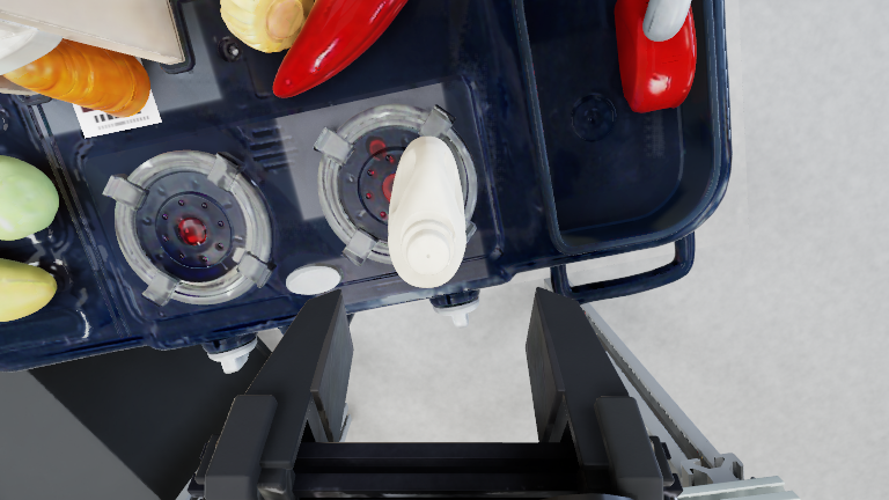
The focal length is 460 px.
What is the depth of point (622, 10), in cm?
23.2
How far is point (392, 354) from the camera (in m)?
0.844
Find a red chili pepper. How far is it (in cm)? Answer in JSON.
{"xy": [311, 54], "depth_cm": 20.4}
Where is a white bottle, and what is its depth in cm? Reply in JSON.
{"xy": [433, 260], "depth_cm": 14.0}
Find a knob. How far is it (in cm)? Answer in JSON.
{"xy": [239, 359], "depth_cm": 27.3}
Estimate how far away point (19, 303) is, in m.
0.225
